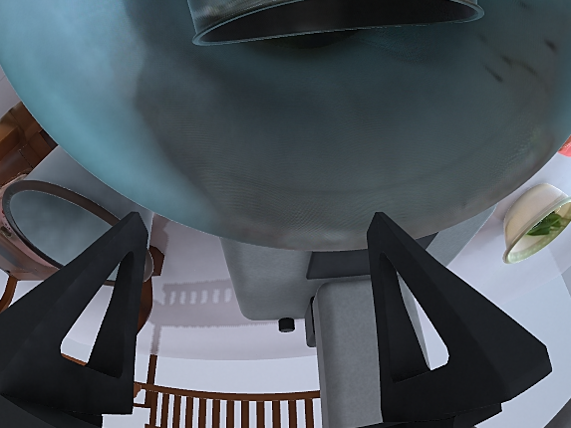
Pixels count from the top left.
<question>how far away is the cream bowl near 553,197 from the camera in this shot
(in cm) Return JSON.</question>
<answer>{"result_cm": 54.6}</answer>
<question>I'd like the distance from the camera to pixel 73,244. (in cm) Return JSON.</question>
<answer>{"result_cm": 29.7}</answer>
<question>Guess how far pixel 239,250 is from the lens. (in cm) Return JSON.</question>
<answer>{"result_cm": 37.8}</answer>
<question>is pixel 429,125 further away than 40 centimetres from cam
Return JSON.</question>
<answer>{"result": false}</answer>
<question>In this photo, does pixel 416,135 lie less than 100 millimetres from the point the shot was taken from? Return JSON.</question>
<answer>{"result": false}</answer>
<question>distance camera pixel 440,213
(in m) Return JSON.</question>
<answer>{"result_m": 0.166}</answer>
